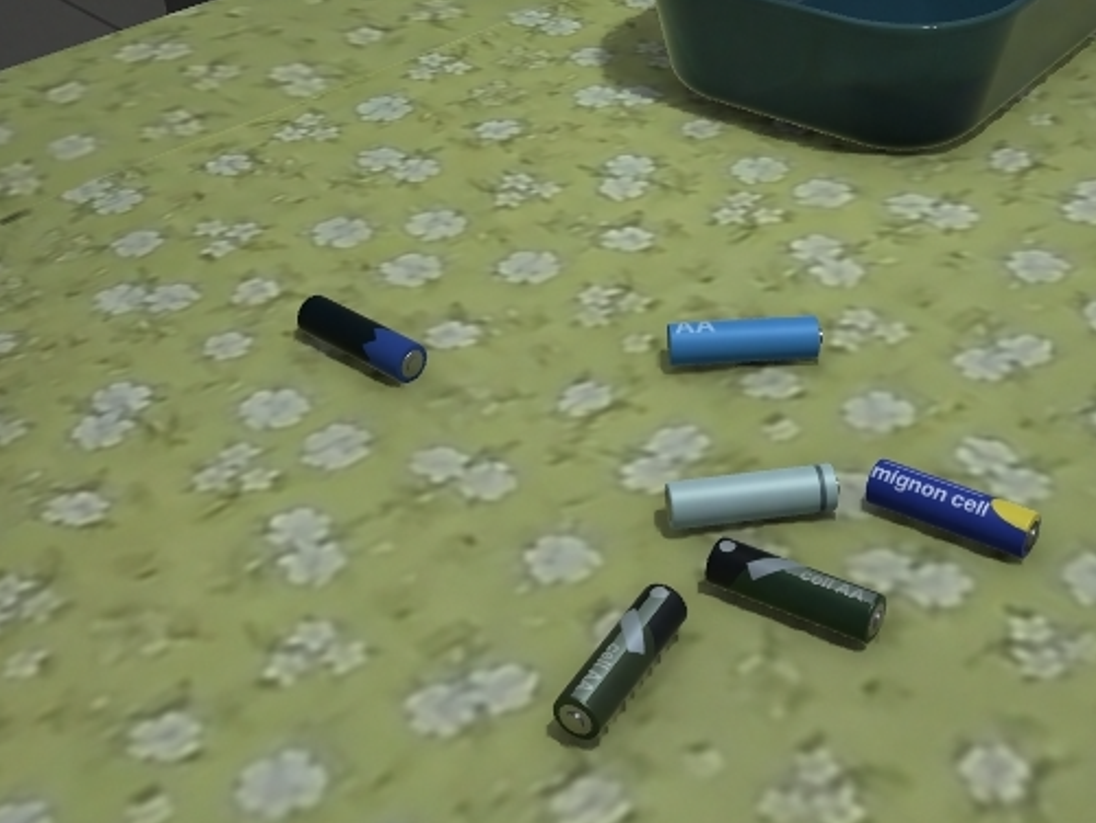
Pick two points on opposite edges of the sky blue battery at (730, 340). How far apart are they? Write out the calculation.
True span ≈ 5.0 cm
Edge pixels: (667, 344), (822, 336)
Span in the image = √((822 − 667)² + (344 − 336)²) = 155 px
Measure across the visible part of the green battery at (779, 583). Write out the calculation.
True span ≈ 5.1 cm
Edge pixels: (709, 557), (883, 622)
Span in the image = √((883 − 709)² + (622 − 557)²) = 186 px
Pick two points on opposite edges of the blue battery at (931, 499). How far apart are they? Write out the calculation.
True span ≈ 5.1 cm
Edge pixels: (868, 477), (1037, 538)
Span in the image = √((1037 − 868)² + (538 − 477)²) = 180 px
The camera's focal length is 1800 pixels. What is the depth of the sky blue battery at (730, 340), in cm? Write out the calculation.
Depth = focal length × true span ÷ span in the image = 1800 × 5.0 ÷ 155 = 58.1 cm
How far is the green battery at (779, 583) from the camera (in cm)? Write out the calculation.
Depth = focal length × true span ÷ span in the image = 1800 × 5.1 ÷ 186 = 49.4 cm
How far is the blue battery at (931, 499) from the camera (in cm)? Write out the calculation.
Depth = focal length × true span ÷ span in the image = 1800 × 5.1 ÷ 180 = 51.0 cm
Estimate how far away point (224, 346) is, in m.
0.607
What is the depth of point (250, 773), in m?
0.449
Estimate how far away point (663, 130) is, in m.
0.730
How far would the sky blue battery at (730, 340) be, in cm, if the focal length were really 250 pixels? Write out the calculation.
Depth = focal length × true span ÷ span in the image = 250 × 5.0 ÷ 155 = 8.1 cm
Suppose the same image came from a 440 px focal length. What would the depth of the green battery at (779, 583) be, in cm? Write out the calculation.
Depth = focal length × true span ÷ span in the image = 440 × 5.1 ÷ 186 = 12.1 cm
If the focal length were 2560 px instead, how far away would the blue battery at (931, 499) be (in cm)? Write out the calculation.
Depth = focal length × true span ÷ span in the image = 2560 × 5.1 ÷ 180 = 72.5 cm
